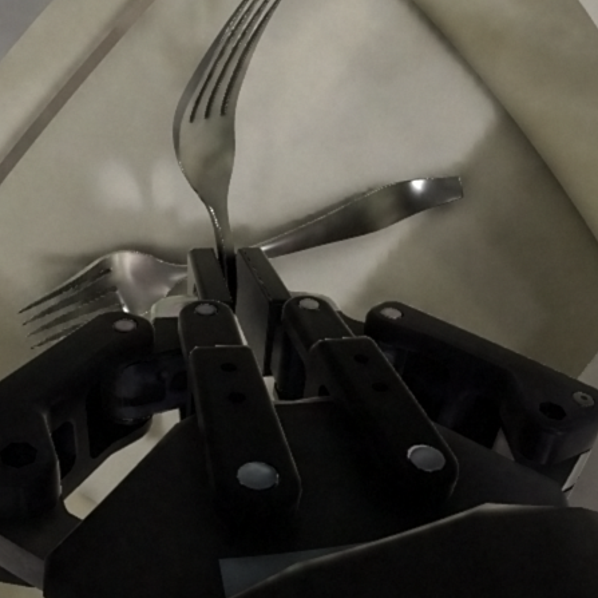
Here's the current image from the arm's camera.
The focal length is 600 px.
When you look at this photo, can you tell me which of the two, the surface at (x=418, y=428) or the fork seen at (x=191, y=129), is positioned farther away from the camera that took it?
The fork seen at (x=191, y=129)

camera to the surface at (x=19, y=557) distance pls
7.5 centimetres

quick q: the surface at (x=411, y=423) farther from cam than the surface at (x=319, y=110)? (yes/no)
No

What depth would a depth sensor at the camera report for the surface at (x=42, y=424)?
8.7 centimetres

